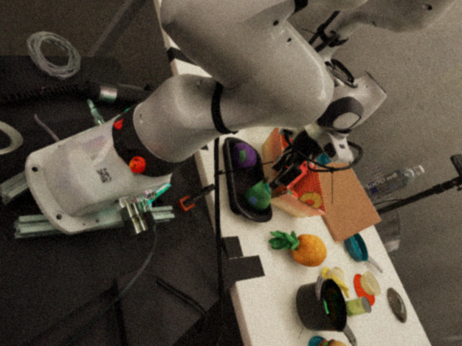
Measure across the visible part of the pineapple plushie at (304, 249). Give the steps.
Real size ≈ 15.9 cm
Edges: (269, 242), (326, 254)
Apparent size = √((326 - 269)² + (254 - 242)²) = 58 px
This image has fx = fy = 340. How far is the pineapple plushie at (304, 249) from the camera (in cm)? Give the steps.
Depth = focal length × real size / apparent size = 340 × 15.9 / 58 = 93.2 cm
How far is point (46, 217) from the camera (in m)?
0.485
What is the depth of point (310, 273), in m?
0.966
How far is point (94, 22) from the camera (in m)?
2.074
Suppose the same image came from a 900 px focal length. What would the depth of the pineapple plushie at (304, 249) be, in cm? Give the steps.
Depth = focal length × real size / apparent size = 900 × 15.9 / 58 = 246.7 cm
